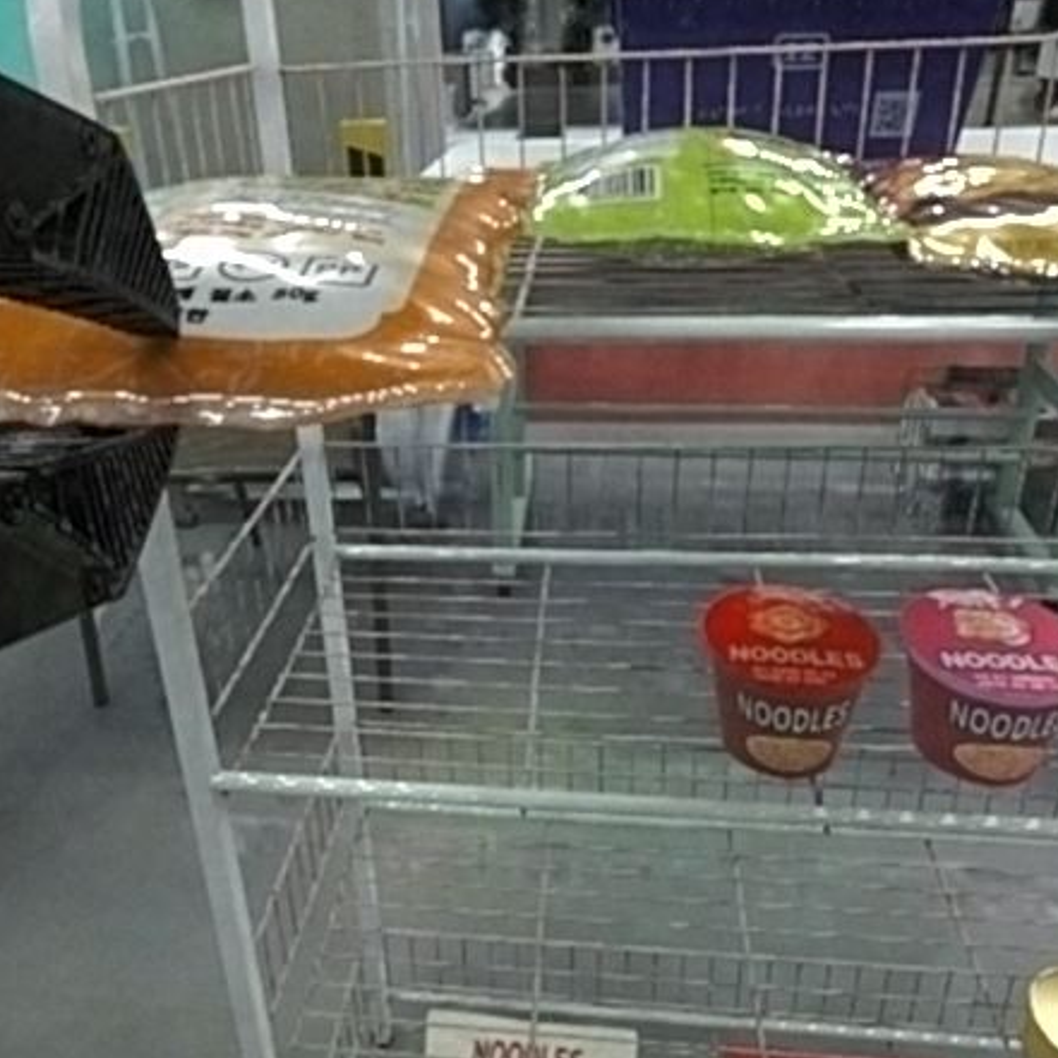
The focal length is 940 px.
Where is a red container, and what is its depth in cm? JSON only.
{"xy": [1004, 708], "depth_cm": 47.4}
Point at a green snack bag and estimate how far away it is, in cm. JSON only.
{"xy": [778, 181], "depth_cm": 41.3}
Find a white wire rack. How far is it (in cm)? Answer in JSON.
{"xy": [176, 646], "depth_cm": 48.6}
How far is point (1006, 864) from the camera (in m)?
1.16
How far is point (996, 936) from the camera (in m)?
1.07
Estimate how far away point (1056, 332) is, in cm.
37.3
